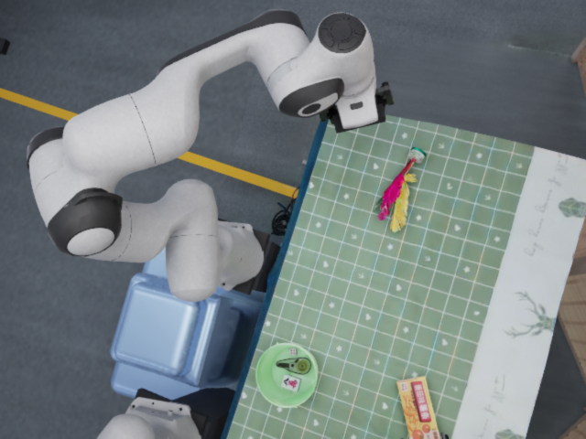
Q: Taking depth into account, what's the distance between the point at column 199, row 405 and the green bucket at pixel column 265, row 380 in metres? No need to be exact.
A: 0.3
Q: Taking depth into account, what's the distance between the point at column 478, row 360 and the correction tape dispenser at pixel column 293, row 363 in metres? No need to be exact.
A: 0.5
Q: Taking depth into account, what's the distance between the point at column 382, row 209 and the point at column 309, row 213 in metres? No need to be exact.
A: 0.2
Q: Taking depth into account, what's the distance between the point at column 577, row 294 and the point at column 357, row 130 in metres? No need to be exact.
A: 0.9
